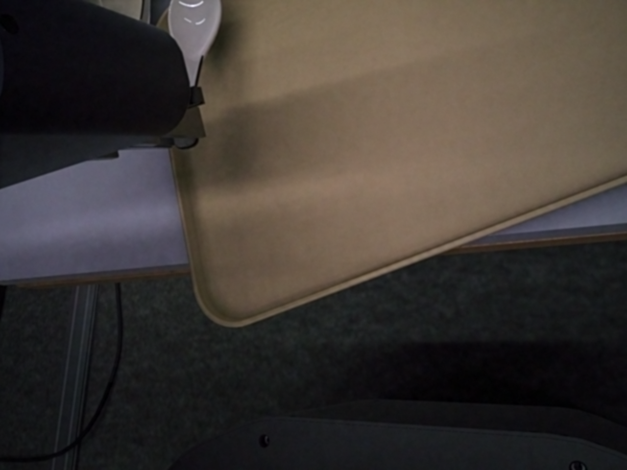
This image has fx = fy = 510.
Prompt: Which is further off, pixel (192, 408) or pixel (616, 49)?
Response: Pixel (192, 408)

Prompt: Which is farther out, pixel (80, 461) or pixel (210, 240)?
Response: Pixel (80, 461)

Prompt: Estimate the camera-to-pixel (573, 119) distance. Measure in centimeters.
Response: 26.2cm

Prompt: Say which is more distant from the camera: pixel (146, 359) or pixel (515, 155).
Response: Pixel (146, 359)

